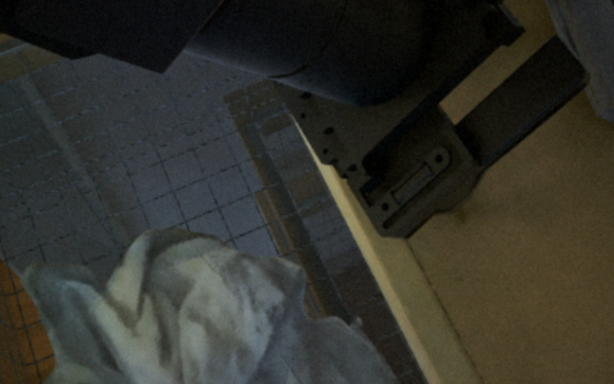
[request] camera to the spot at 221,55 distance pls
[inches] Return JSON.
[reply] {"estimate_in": 10.3}
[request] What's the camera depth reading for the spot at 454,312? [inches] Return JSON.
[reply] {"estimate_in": 15.5}
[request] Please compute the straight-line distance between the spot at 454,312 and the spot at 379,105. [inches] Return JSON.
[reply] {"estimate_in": 4.7}
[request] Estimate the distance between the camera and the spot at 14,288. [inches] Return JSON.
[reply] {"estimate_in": 29.8}
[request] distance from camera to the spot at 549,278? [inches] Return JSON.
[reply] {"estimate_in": 15.7}
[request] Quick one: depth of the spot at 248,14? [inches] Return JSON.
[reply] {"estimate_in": 9.6}
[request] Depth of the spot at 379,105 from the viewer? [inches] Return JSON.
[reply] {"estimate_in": 12.8}
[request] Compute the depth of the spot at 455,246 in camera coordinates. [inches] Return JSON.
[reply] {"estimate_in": 16.2}
